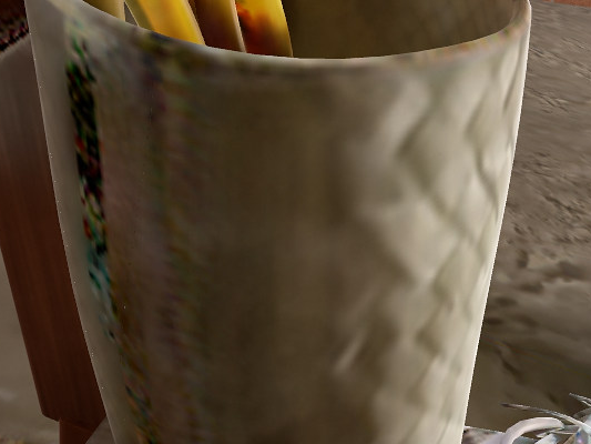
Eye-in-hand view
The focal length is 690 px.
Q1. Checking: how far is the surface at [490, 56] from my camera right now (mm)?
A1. roughly 74 millimeters

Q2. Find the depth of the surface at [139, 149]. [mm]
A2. roughly 65 millimeters

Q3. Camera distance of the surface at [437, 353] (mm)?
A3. roughly 90 millimeters

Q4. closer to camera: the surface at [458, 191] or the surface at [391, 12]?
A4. the surface at [458, 191]

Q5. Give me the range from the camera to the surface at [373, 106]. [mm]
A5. roughly 65 millimeters

